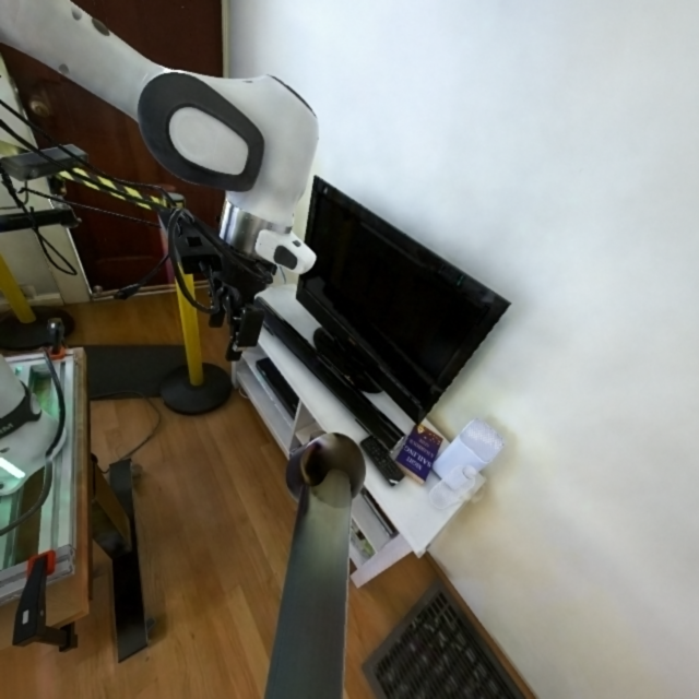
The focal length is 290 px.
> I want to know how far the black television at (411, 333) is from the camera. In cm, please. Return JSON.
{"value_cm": 92.4}
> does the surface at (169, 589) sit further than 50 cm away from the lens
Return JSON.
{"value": true}
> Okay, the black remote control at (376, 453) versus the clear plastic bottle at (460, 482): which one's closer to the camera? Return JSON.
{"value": "clear plastic bottle"}
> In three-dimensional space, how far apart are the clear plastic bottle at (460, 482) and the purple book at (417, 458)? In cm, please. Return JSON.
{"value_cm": 19.2}
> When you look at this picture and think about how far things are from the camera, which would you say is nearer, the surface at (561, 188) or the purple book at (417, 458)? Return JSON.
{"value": "surface at (561, 188)"}
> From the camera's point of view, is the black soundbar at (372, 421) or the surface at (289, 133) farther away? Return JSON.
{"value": "black soundbar at (372, 421)"}
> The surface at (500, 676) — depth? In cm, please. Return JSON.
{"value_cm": 111.1}
